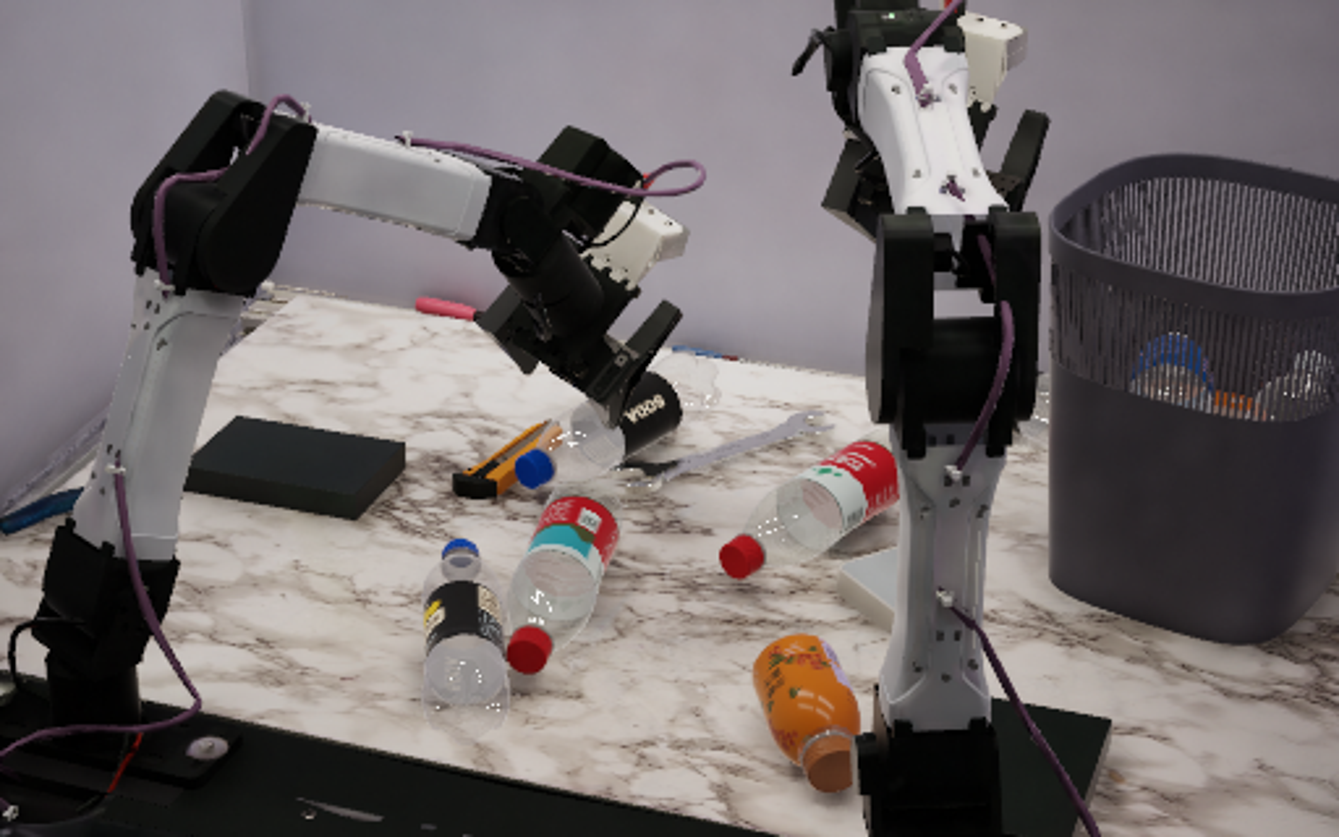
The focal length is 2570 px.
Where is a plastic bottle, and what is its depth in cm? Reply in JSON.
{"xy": [780, 521], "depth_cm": 201.2}
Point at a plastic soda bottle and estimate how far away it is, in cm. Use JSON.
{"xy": [482, 689], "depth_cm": 179.3}
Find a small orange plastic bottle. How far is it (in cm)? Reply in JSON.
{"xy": [798, 702], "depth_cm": 177.2}
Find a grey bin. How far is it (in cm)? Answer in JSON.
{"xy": [1225, 542], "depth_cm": 190.5}
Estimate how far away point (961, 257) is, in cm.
144.8
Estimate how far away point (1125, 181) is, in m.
2.032
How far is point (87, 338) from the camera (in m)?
2.307
